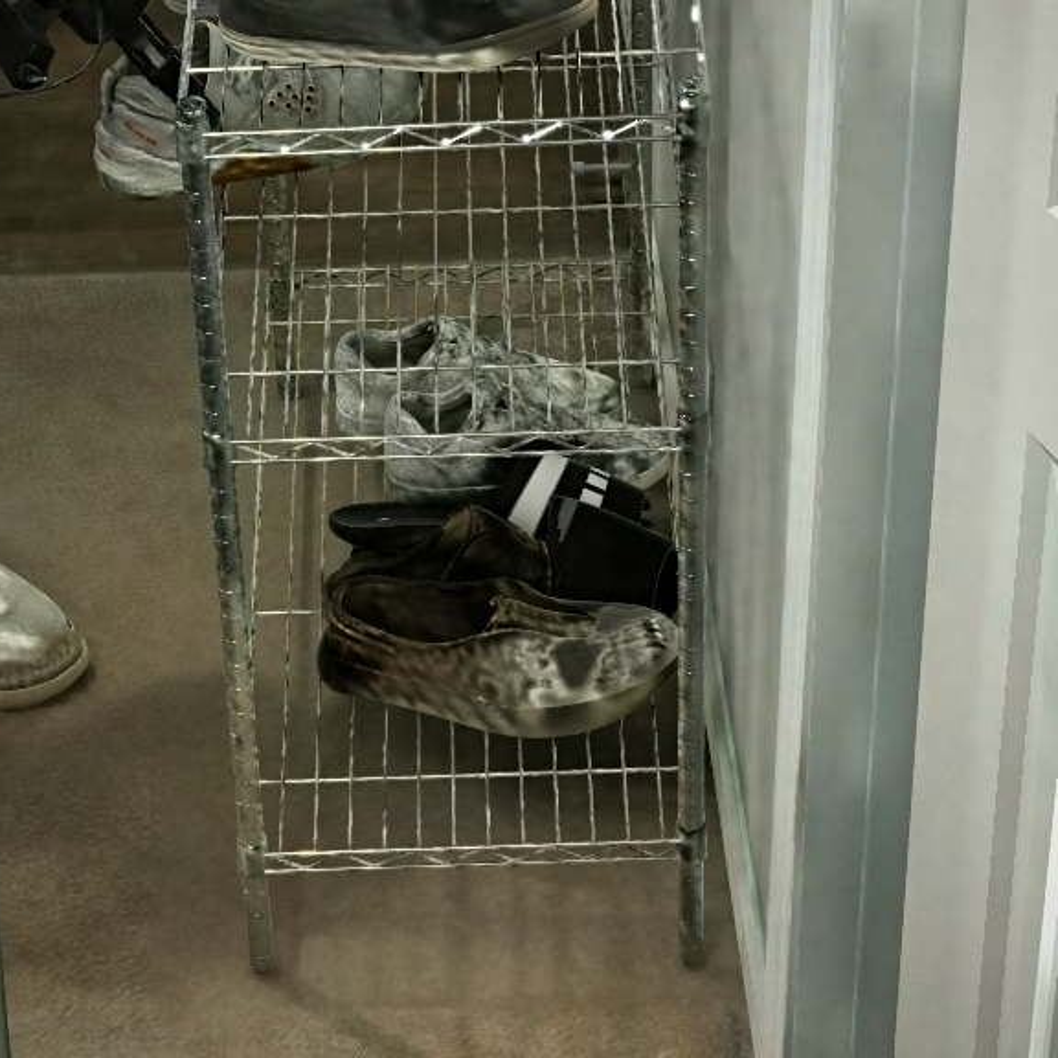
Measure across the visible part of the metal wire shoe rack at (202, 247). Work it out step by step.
Actual size: about 39.5 cm
Edges: (209, 487), (704, 487)
Size in the image = 704 - 209 = 495 px
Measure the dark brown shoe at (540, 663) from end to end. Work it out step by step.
Actual size: about 30.2 cm
Edges: (328, 617), (660, 690)
Size in the image = sqrt((660 - 328)^2 + (690 - 617)^2) = 340 px
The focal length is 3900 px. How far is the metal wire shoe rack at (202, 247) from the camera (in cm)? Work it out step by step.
Distance from the camera = focal length * actual size / size in the image = 3900 * 39.5 / 495 = 311.2 cm
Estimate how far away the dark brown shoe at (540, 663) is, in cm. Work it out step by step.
Distance from the camera = focal length * actual size / size in the image = 3900 * 30.2 / 340 = 346.4 cm
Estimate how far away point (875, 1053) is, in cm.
313.3
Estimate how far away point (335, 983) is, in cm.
342.6
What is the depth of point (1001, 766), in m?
2.82
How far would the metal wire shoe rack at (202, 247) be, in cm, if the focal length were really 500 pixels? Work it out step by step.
Distance from the camera = focal length * actual size / size in the image = 500 * 39.5 / 495 = 39.9 cm
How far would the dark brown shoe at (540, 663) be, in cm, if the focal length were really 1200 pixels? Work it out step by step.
Distance from the camera = focal length * actual size / size in the image = 1200 * 30.2 / 340 = 106.6 cm
